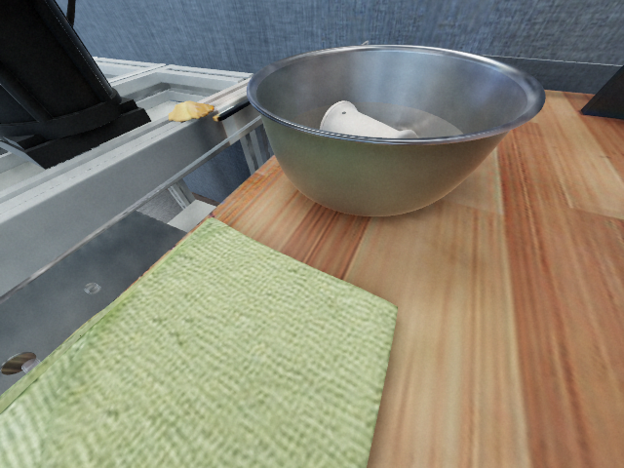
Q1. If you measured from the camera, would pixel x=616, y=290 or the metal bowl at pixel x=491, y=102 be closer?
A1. pixel x=616, y=290

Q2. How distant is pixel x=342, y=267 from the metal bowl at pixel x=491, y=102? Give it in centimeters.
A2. 10.8 centimetres

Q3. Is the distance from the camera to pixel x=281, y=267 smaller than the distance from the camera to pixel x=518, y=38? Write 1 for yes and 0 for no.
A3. 1

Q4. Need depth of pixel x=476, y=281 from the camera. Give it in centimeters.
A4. 8.1 centimetres

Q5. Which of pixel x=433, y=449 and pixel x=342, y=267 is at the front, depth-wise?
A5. pixel x=433, y=449

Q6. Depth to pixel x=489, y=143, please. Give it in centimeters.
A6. 6.7 centimetres

